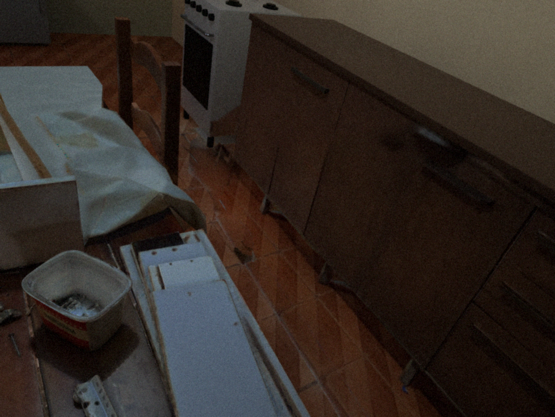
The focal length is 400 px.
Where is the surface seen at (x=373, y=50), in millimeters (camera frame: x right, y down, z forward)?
(422, -691, 1765)

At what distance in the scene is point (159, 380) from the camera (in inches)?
20.54

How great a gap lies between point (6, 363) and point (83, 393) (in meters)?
0.111

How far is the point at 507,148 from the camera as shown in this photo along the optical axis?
110.8cm

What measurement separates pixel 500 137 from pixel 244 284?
3.695 ft

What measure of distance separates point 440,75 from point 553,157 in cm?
66.3

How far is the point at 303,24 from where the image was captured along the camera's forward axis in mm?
1946

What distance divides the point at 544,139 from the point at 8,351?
4.654 feet

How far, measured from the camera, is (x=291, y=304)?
5.633 feet

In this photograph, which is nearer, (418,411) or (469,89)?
(418,411)

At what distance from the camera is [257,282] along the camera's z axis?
1.786 m

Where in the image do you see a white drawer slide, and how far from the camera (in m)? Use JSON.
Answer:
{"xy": [89, 395], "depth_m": 0.485}

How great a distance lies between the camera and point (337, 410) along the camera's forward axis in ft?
4.518

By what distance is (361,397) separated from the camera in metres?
1.435

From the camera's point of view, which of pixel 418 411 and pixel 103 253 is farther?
pixel 418 411

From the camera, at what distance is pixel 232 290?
2.107 ft

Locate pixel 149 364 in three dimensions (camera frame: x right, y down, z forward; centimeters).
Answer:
(-17.1, 20.8, 53.7)
